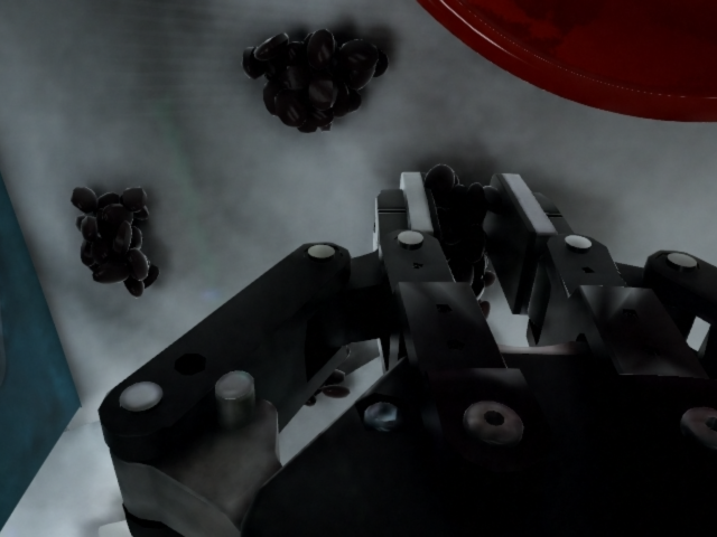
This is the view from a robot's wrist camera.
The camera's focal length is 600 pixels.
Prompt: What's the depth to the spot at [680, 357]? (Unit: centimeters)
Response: 8.8

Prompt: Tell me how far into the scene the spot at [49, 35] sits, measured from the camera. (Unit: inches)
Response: 6.2

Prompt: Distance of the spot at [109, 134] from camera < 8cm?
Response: no

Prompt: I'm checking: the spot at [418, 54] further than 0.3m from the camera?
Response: no

